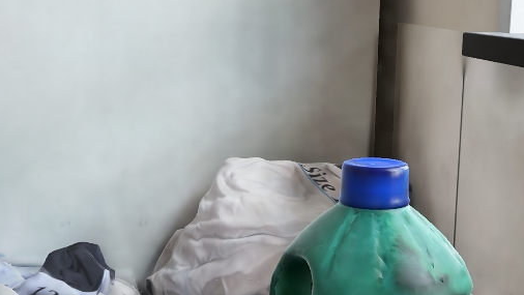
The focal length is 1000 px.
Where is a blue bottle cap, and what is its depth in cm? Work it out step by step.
Position in the image: (370, 176)
Opposite edges: (340, 184), (407, 184)
Apparent size = 407 − 340 = 67 px
Physical size ≈ 3.2 cm
Depth = focal length × physical size / apparent size = 1000 × 3.2 / 67 = 47.8 cm
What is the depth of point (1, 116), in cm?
111.9
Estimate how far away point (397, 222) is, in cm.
47.4
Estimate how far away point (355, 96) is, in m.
1.18
